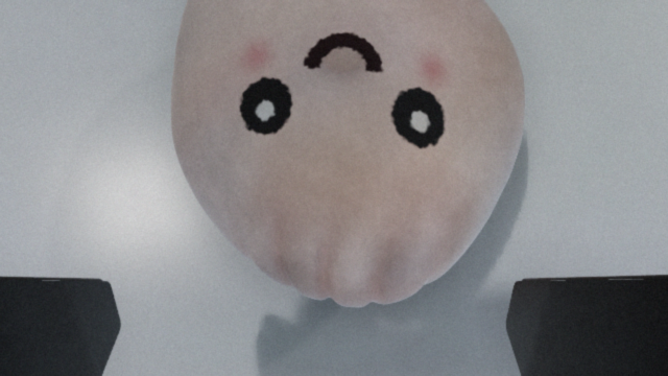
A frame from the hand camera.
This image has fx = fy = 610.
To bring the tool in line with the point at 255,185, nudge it left.
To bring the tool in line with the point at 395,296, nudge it right.
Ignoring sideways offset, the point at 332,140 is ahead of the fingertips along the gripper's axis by 2 cm.
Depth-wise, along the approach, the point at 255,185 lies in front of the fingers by 2 cm.
